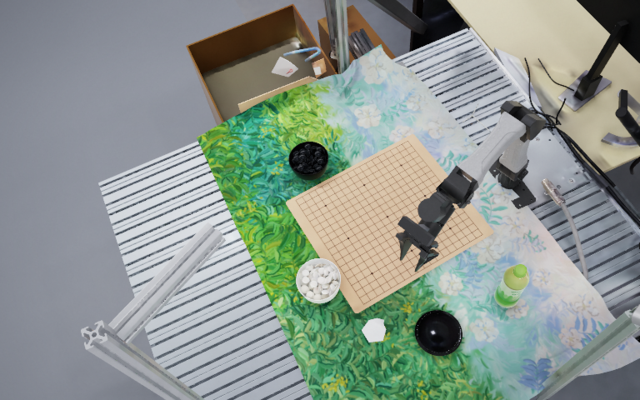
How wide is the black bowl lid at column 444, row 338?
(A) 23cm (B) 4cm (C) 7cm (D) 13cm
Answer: D
